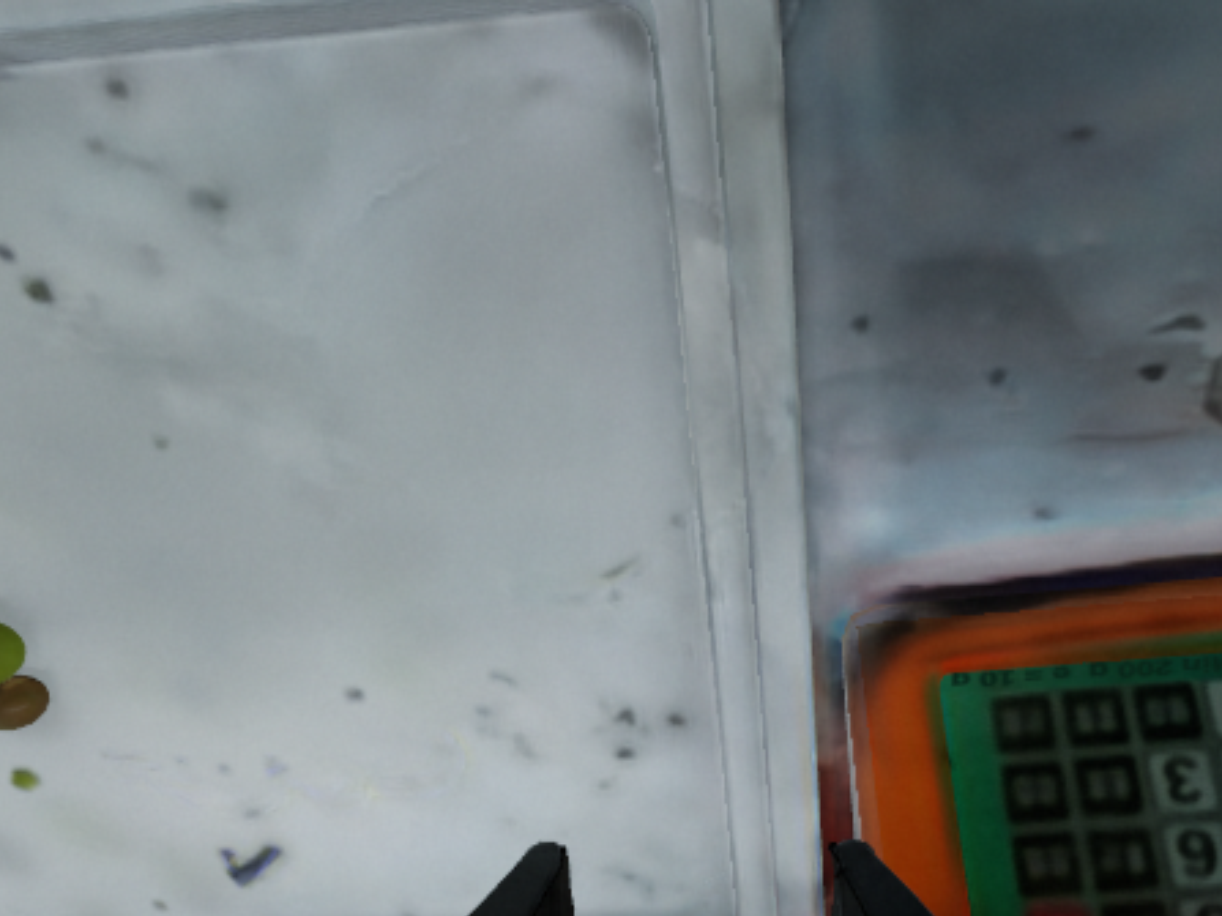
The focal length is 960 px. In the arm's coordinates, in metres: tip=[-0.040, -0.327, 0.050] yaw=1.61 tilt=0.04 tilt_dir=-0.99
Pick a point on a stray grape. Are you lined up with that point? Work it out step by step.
Stray grape: at (28, 701)
Going straight down, the gripper lands at: (718, 630)
Offset right in the picture: about -0.183 m
Offset up in the picture: about -0.037 m
Picture right, in the arm's axes = (cos(yaw), sin(yaw)) = (cos(1.61), sin(1.61)) = (-0.039, 0.999)
Picture up, in the arm's axes = (-sin(yaw), cos(yaw)) = (-0.999, -0.039)
Move = offset right * picture right + offset up * picture up = -0.183 * (-0.039, 0.999) + (-0.037) * (-0.999, -0.039) = (0.044, -0.181) m
Target = tip + move = (-0.040, -0.327) + (0.044, -0.181) = (0.004, -0.508) m
Length of the move = sqrt(0.044^2 + (-0.181)^2) = 0.186 m
Lined up (within 0.02 m)? 0.186 >= 0.02, so no
